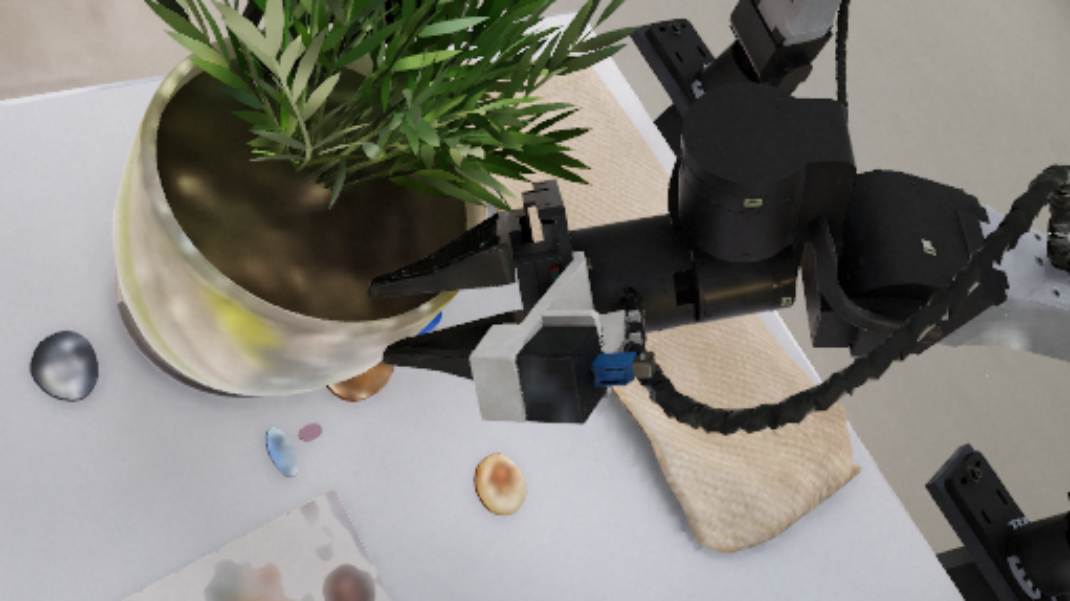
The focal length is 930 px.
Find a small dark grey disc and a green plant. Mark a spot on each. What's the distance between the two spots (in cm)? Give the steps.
Small dark grey disc: at (74, 371), depth ≈ 49.9 cm
Green plant: at (315, 204), depth ≈ 47.5 cm
Difference across the image ≈ 16.3 cm
Depth difference = 49.9 - 47.5 = 2.4 cm
Straight-line distance = √(difference across the image² + depth difference²) = √(16.3² + 2.4²) = 16.5 cm
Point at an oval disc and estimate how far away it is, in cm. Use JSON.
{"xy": [491, 486], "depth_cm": 59.7}
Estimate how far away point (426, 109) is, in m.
0.481
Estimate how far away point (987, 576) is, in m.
0.830
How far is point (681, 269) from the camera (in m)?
0.438
